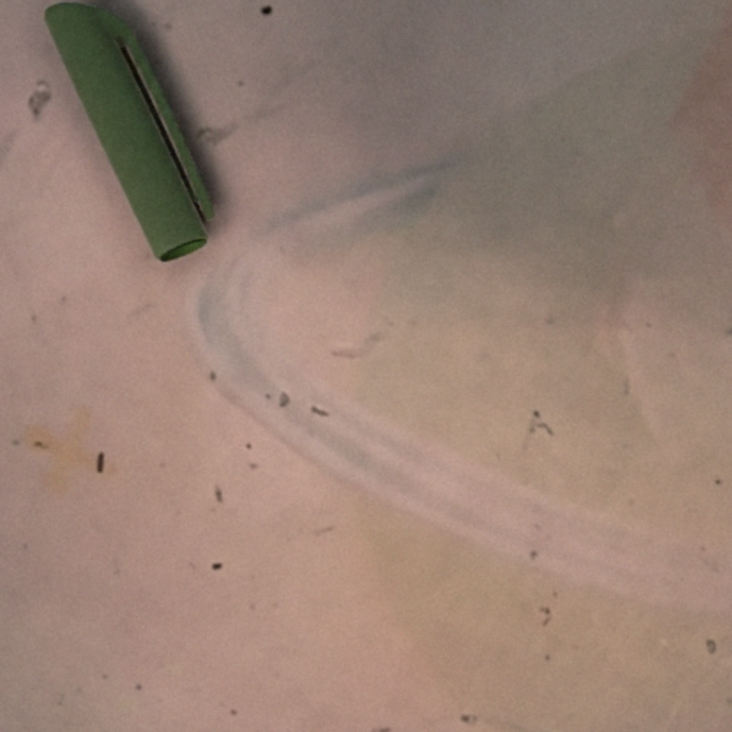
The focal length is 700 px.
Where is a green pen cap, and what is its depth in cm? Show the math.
Position in the image: (133, 123)
Opposite edges: (77, 3), (194, 251)
Apparent size = √((194 - 77)² + (251 - 3)²) = 274 px
True size ≈ 5.8 cm
Distance from the camera = focal length × true size / apparent size = 700 × 5.8 / 274 = 14.8 cm
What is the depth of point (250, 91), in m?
0.165
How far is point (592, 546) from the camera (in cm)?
17.6
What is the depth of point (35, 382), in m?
0.175
